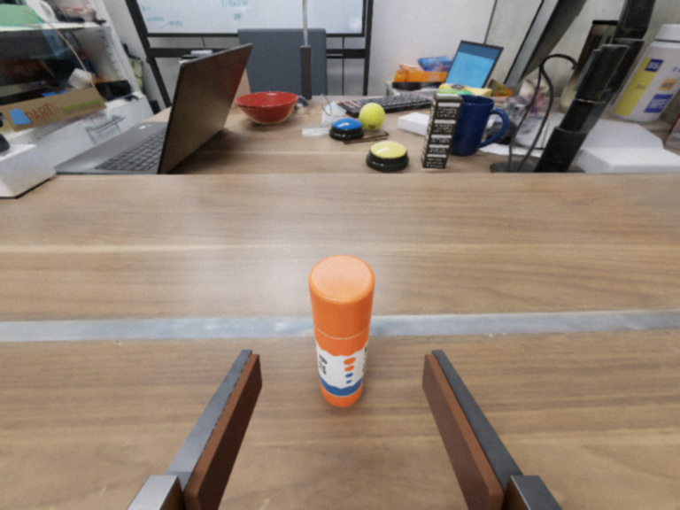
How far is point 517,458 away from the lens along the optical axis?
0.493ft

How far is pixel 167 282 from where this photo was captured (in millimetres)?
248

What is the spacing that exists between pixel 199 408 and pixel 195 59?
0.47 metres

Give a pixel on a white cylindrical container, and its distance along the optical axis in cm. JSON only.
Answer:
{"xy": [646, 95], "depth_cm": 72.7}

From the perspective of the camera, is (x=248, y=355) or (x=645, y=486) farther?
(x=645, y=486)

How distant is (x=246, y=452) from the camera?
0.500 ft

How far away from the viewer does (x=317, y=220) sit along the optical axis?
321 millimetres

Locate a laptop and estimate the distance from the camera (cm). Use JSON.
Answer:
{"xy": [200, 109], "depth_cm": 52.1}

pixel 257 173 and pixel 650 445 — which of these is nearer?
pixel 650 445

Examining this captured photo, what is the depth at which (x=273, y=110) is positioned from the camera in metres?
0.71

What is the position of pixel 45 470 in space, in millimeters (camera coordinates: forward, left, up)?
(147, 158, -116)

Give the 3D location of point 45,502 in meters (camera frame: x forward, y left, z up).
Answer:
(0.137, 0.148, -0.124)

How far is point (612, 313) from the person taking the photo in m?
0.22

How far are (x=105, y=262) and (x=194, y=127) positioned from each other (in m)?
0.38

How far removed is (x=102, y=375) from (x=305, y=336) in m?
0.14

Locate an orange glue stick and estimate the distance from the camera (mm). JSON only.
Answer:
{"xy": [343, 359], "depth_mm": 129}

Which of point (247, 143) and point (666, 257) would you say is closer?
point (666, 257)

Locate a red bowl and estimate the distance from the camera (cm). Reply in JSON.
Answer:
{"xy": [258, 103], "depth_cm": 80.8}

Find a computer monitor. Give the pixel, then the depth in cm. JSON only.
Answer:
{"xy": [542, 25], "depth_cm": 50.6}

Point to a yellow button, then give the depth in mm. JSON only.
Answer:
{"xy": [386, 156], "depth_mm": 517}

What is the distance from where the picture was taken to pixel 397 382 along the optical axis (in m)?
0.18

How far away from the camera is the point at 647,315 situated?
220 millimetres

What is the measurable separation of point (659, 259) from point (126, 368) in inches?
18.68
